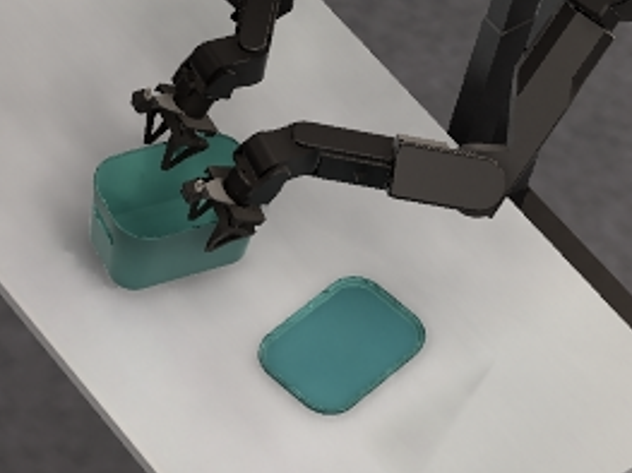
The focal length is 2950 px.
* **sensor-to-point at x=270, y=344 distance:** 4.48 m
* **range to the teal plastic lid at x=328, y=373:** 4.46 m
* **the point at x=179, y=8 camera depth:** 4.88 m
* **the point at x=219, y=361 distance from viewpoint:** 4.44 m
* **the point at x=335, y=325 depth from viewpoint:** 4.52 m
* **camera depth of the point at x=352, y=416:** 4.42 m
* **camera depth of the point at x=308, y=193:** 4.68 m
* **lens-to-point at x=378, y=397 distance:** 4.45 m
